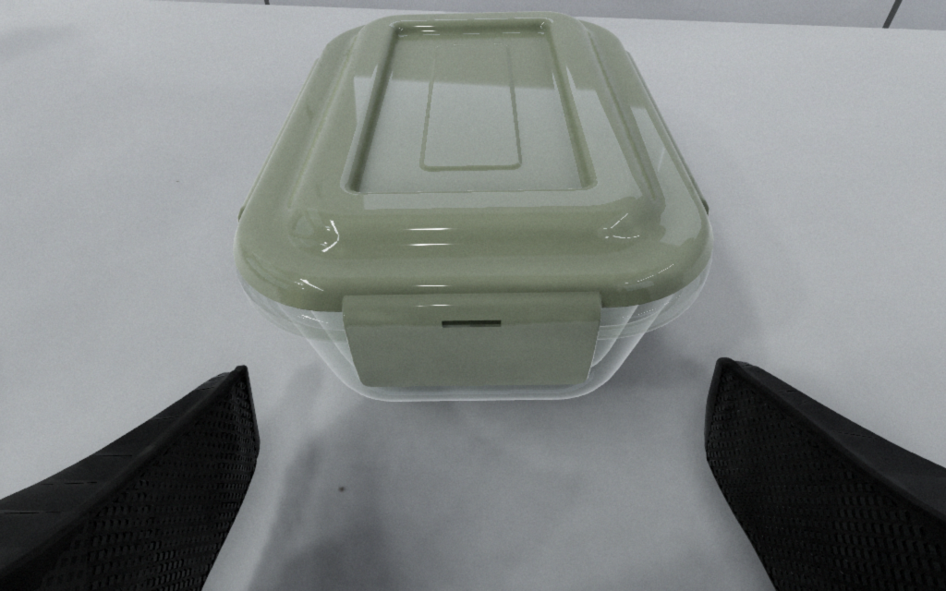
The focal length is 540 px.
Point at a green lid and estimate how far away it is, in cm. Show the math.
Pixel: (469, 203)
Edge pixels: (243, 201), (703, 195)
Size in the image = √((703 − 243)² + (201 − 195)²) = 460 px
Physical size ≈ 9.9 cm
Depth = focal length × physical size ÷ size in the image = 540 × 9.9 ÷ 460 = 11.6 cm
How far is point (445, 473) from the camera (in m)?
0.133
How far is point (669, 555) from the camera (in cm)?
11.9
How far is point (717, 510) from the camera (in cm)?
12.5
